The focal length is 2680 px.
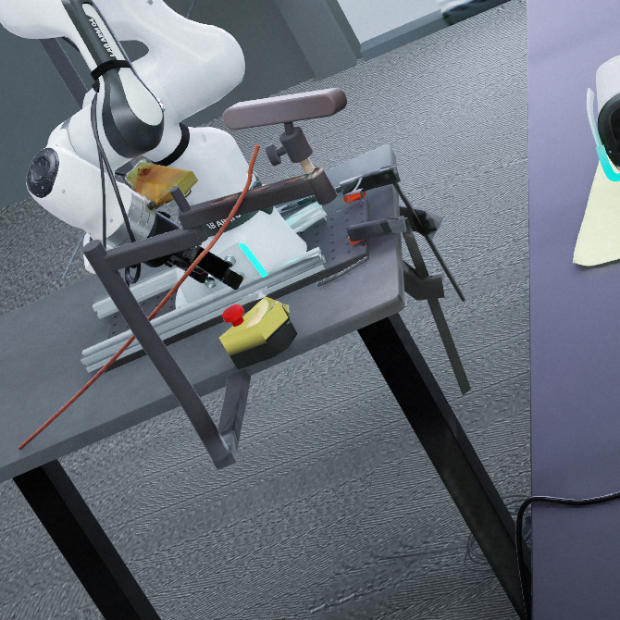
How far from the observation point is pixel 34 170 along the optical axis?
3674 millimetres

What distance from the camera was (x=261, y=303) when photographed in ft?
12.858

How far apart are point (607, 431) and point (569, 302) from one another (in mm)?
366

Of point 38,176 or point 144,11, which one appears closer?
point 38,176

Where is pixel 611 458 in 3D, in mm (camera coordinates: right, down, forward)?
(395, 195, 3516)

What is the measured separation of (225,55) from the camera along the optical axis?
12.866 ft

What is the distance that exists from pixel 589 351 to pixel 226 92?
67.1 cm

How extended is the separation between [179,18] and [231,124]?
499 mm

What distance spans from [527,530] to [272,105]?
4.781ft

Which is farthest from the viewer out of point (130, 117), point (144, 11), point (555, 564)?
point (144, 11)

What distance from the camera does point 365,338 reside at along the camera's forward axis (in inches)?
163.34

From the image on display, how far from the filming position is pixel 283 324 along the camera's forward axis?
3.905 m

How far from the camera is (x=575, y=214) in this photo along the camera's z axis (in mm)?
4101

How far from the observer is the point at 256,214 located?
13.235 feet

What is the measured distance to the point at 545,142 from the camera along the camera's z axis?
14.244 feet

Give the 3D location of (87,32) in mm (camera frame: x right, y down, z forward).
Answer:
(-308, -383, 3706)

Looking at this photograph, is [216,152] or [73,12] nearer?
[73,12]
